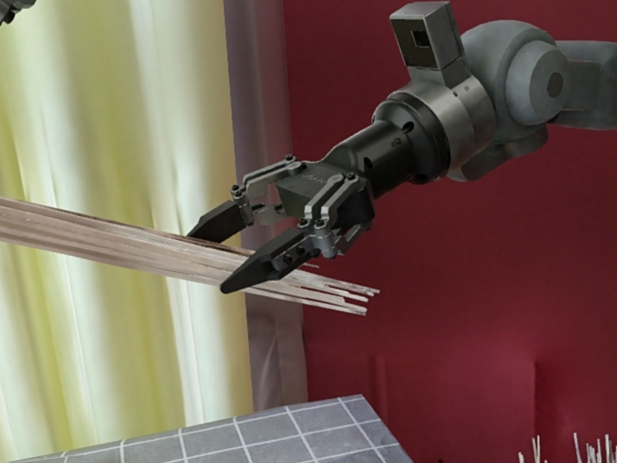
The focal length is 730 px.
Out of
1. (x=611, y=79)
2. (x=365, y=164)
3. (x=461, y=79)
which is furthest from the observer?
(x=611, y=79)

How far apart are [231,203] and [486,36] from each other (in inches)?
9.22

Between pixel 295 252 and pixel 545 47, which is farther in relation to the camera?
pixel 545 47

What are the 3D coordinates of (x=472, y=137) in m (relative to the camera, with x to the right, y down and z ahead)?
(0.119, -0.068, 0.534)

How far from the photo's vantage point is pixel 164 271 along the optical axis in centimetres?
43.8

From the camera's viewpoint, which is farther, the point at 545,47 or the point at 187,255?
the point at 545,47

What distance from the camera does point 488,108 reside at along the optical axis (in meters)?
0.54

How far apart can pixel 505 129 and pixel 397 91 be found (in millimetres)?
94

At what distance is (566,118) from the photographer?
2.077 feet

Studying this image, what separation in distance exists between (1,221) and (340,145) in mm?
236

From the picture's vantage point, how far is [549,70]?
21.71 inches

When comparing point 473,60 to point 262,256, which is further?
point 473,60

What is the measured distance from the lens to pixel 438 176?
54.3 cm

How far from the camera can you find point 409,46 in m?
0.54

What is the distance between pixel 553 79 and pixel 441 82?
0.09 metres

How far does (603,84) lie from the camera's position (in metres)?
0.60

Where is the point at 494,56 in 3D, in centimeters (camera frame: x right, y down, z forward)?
(13.9, -13.1, 55.0)

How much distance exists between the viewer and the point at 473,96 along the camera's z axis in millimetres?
537

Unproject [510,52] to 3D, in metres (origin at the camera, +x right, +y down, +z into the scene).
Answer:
(0.151, -0.134, 0.550)

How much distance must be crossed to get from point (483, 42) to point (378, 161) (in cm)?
13.8

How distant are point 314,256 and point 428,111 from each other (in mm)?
139

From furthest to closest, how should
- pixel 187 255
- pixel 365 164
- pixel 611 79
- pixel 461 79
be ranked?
pixel 611 79, pixel 461 79, pixel 365 164, pixel 187 255

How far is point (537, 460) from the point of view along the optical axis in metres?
1.03
